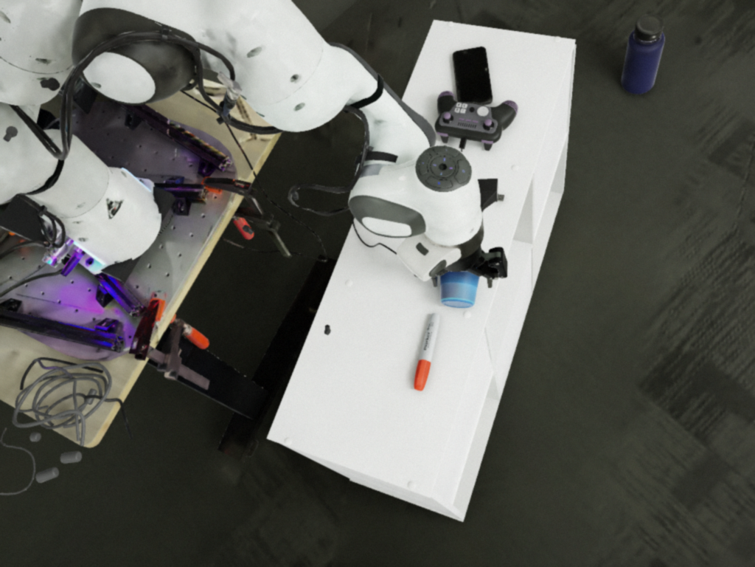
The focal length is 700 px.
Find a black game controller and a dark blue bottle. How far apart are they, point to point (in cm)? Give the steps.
Black game controller: at (495, 122), depth ≈ 127.8 cm
Dark blue bottle: at (650, 26), depth ≈ 178.1 cm
Difference in the image plane ≈ 60.2 cm
Depth difference = 178.1 - 127.8 = 50.3 cm
Straight-line distance = √(difference in the image plane² + depth difference²) = √(60.2² + 50.3²) = 78.4 cm
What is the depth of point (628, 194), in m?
1.875
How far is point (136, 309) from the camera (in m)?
1.155
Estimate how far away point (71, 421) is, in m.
1.135
